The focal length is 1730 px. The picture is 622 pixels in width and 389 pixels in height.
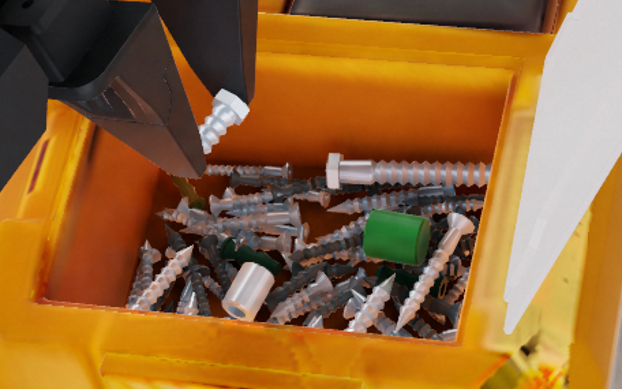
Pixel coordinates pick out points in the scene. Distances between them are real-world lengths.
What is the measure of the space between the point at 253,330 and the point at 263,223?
8.5 cm

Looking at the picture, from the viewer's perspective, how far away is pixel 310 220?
54.9 centimetres

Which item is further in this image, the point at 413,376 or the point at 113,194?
the point at 113,194

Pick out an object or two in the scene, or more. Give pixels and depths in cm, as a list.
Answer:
- hex bolt [345,168]: 53.7 cm
- screw [373,307]: 50.8 cm
- small silver metal fitting [248,290]: 51.6 cm
- short bolt [214,124]: 46.8 cm

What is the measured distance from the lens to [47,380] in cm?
48.0

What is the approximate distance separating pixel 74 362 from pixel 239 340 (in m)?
0.048

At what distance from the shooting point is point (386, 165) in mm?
536

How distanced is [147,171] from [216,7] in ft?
0.404

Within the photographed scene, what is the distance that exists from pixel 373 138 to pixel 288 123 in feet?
0.090

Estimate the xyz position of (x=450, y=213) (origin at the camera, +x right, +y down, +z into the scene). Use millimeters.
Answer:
(42, 6, 521)

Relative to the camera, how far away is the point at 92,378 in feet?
1.557

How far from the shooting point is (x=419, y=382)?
0.444 metres

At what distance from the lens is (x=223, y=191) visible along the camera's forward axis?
0.562 metres

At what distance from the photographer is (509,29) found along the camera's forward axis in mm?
513

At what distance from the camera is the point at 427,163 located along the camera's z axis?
53.4 centimetres

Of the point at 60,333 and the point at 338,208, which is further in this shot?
the point at 338,208

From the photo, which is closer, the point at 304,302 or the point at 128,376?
the point at 128,376

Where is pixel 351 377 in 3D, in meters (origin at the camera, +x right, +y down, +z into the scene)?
(0.010, 0.048, 0.449)
